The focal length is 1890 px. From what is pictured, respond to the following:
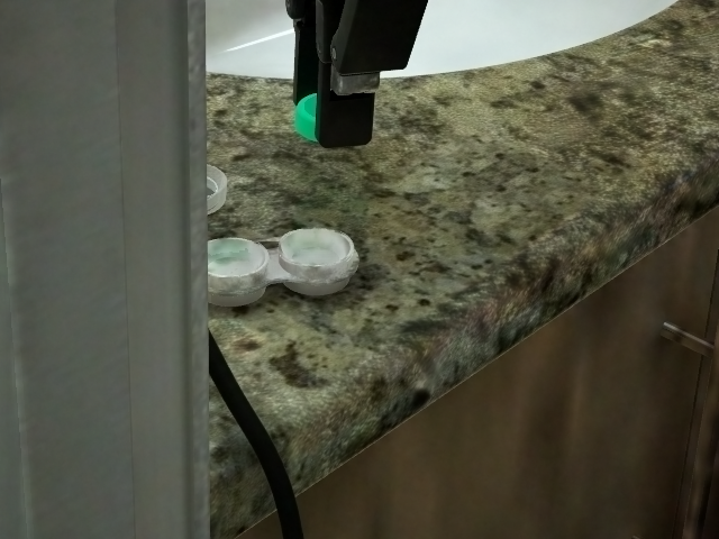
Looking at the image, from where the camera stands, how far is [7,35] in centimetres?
36.5

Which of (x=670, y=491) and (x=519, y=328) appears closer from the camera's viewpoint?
(x=519, y=328)

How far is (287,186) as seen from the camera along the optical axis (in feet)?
2.478

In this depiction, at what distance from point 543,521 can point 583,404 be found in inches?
2.36

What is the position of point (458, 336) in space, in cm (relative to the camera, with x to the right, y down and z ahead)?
(3.6, 2.4, 68.7)

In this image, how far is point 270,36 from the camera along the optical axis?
1.214 meters

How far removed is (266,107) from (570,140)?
5.14 inches

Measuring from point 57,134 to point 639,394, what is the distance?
576mm

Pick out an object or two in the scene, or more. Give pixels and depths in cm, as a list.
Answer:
- power cord (266, 459): 60.3 cm

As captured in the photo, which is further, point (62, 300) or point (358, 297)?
point (358, 297)

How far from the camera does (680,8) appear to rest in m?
0.917

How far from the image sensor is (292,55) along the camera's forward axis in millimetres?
1204

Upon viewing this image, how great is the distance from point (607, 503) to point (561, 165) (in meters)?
0.229

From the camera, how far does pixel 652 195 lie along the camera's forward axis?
76.8 centimetres

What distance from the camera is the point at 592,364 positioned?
865 millimetres

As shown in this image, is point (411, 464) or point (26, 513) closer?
point (26, 513)

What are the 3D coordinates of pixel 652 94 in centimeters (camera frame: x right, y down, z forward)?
(12.9, -7.7, 83.6)

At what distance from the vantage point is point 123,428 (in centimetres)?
44.0
